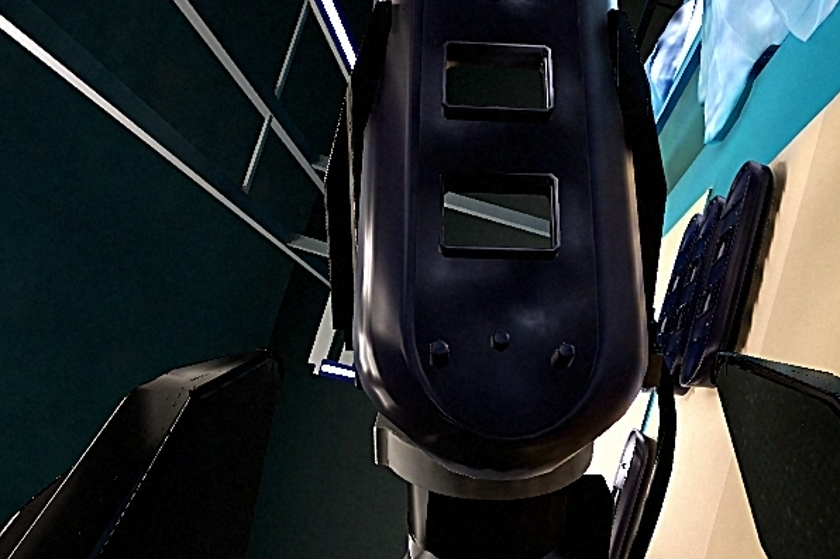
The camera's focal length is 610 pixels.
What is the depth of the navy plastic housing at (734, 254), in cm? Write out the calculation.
Physical size ≈ 14.7 cm
Edges: (700, 387), (759, 163)
Size in pixels = √((759 − 700)² + (387 − 163)²) = 232 px
Distance = focal length × physical size / size in pixels = 610 × 14.7 / 232 = 38.7 cm
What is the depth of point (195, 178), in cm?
150.8
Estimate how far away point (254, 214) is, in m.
1.801
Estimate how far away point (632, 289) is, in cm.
12.6
